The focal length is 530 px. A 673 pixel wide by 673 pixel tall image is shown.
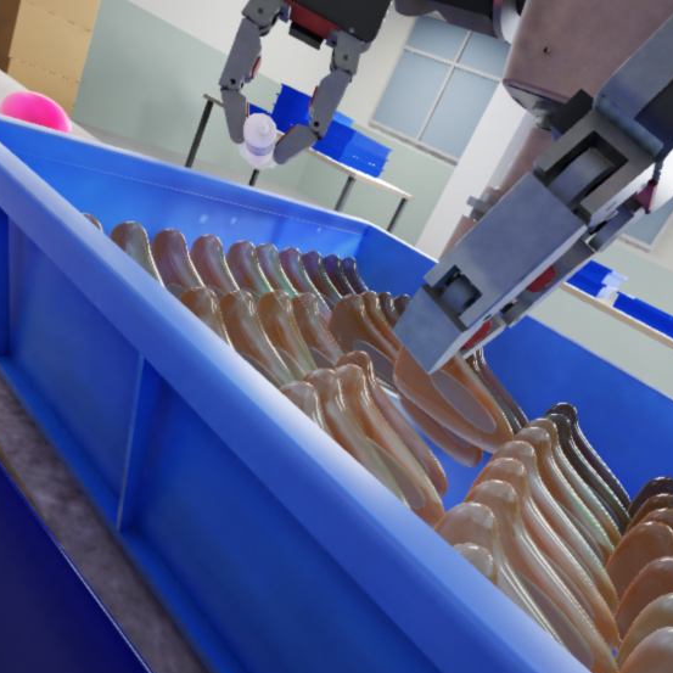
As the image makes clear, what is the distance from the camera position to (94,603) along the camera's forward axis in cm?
13.0

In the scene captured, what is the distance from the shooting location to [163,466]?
0.180m

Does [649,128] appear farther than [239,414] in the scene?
Yes

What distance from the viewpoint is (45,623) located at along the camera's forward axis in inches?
4.77

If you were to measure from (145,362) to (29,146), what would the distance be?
202 millimetres

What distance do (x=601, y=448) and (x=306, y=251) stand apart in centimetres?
31.1

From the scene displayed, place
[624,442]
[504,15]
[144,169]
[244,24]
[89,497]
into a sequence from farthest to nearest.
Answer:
[504,15] → [244,24] → [624,442] → [144,169] → [89,497]

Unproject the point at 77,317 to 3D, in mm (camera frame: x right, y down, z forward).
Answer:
(-101, -8, 205)

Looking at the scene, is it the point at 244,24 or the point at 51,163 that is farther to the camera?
the point at 244,24

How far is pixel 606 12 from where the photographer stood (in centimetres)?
67.0

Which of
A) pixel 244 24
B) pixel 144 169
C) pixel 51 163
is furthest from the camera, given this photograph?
pixel 244 24

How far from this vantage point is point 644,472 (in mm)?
417

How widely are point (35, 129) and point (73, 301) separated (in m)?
0.139

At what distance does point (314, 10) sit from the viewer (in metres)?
0.558

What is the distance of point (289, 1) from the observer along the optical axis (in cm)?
55.1

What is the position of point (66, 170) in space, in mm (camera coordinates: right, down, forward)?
(-157, -96, 304)

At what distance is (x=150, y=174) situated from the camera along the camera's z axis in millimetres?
347

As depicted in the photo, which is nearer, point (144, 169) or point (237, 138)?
point (144, 169)

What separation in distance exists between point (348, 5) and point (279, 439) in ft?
1.903

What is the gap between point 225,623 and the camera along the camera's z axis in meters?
0.169

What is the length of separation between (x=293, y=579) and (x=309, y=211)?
1.259ft

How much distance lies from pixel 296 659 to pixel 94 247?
141 mm

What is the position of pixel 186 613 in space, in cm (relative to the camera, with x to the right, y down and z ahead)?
(-5.0, 9.2, 17.6)
